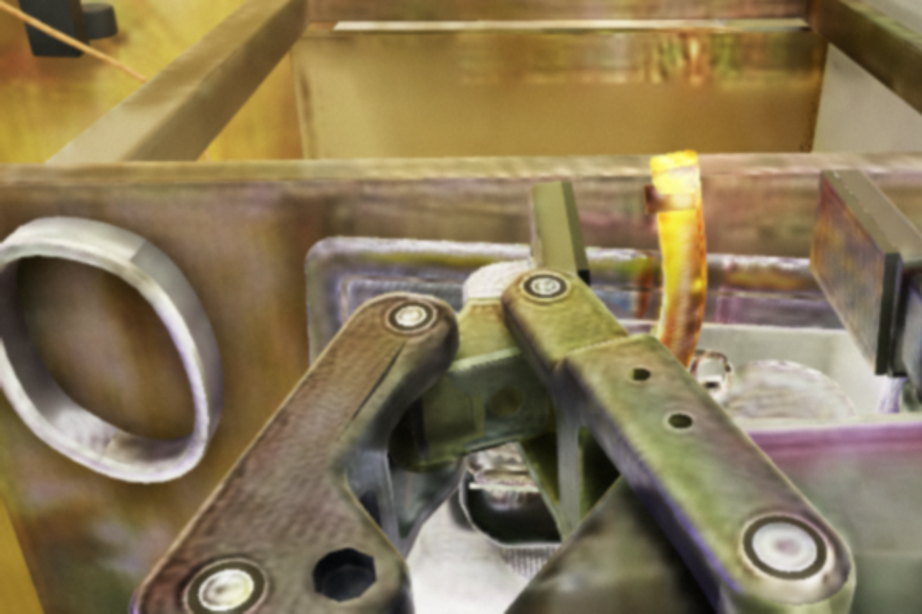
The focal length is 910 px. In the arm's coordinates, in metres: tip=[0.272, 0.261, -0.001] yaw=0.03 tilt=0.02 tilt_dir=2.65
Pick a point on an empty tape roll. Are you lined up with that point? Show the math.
Empty tape roll: at (104, 453)
Where the gripper would land: (674, 182)
Offset right in the picture ≈ -0.152 m
Offset up in the picture ≈ -0.087 m
Picture right, in the arm's axes = (cos(yaw), sin(yaw)) = (cos(0.03), sin(0.03)) = (1.000, 0.030)
Picture up, in the arm's axes = (-sin(yaw), cos(yaw)) = (-0.030, 1.000)
Move = offset right × picture right + offset up × picture up = -0.152 × (1.000, 0.030) + (-0.087) × (-0.030, 1.000) = (-0.149, -0.092) m
New position = tip + move = (0.272, 0.261) + (-0.149, -0.092) = (0.123, 0.169) m
Length of the move = √((-0.149)² + (-0.092)²) = 0.175 m
Lined up (within 0.02 m)? 0.175 ≥ 0.02, so no
